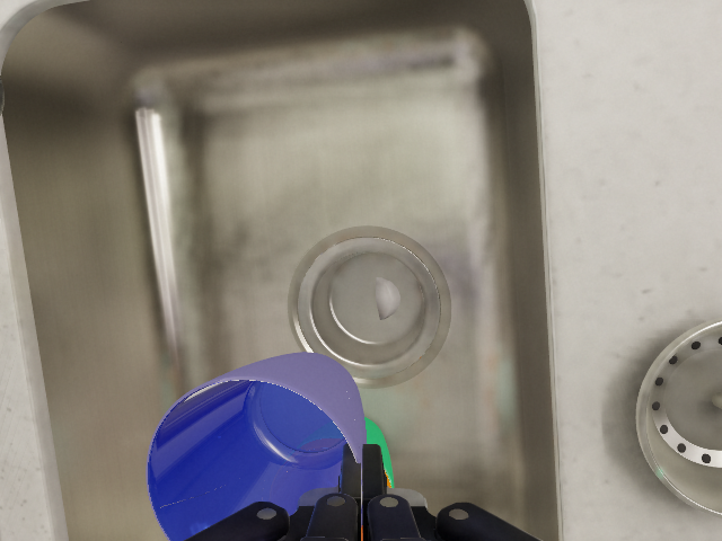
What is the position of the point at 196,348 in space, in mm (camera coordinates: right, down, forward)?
(-131, 63, 441)

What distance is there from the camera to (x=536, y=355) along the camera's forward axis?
30.7cm

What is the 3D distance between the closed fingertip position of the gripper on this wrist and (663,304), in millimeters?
149

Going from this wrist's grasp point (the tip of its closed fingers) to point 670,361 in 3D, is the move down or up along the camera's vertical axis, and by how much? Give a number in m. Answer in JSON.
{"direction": "up", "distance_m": 0.033}

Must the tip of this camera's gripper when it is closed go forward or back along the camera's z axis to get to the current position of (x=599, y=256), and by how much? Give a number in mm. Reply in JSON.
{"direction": "forward", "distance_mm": 43}

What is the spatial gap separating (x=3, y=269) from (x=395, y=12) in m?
0.268

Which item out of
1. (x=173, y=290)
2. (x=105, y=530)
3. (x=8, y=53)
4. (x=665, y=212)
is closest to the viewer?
(x=665, y=212)

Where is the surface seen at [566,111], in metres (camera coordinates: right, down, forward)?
(0.088, -0.068, 0.236)

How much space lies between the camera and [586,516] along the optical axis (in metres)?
0.256

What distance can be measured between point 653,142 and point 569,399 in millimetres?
118

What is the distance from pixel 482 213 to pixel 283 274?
0.156 metres

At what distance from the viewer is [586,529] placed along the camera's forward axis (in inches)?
10.11

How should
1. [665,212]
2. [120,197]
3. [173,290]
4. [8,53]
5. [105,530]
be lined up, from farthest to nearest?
[173,290] > [120,197] > [105,530] > [8,53] > [665,212]

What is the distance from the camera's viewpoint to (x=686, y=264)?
0.775 ft

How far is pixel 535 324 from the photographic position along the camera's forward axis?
11.94 inches

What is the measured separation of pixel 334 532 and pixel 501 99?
0.306 metres

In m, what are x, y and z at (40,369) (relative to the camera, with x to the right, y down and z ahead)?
(-0.174, 0.054, 0.300)

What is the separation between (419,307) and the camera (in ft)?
1.490

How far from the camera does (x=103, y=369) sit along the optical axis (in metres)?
0.365

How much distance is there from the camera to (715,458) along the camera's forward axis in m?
0.242

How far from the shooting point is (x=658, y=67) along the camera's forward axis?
0.229 m

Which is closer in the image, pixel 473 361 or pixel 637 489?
pixel 637 489

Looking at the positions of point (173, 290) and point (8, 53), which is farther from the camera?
point (173, 290)

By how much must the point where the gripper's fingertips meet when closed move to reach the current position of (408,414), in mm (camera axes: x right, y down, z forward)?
(36, 38, 226)

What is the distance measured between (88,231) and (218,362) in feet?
0.469

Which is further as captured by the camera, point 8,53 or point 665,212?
point 8,53

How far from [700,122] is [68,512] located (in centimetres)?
38.5
